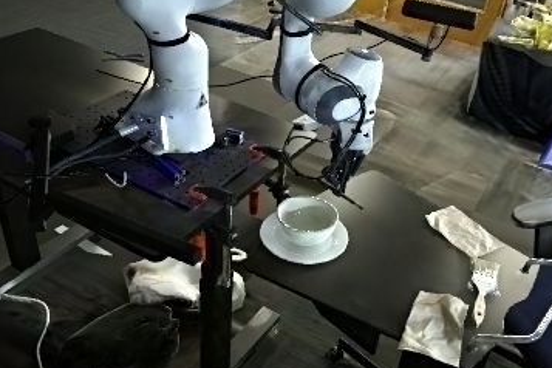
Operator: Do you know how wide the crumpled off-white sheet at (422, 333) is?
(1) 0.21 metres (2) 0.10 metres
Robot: 2
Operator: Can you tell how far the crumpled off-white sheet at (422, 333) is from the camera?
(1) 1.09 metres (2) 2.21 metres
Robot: 1
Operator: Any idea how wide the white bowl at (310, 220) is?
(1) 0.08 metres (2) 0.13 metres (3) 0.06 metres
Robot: 2
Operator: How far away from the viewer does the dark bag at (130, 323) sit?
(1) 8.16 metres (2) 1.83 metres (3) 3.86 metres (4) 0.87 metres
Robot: 2
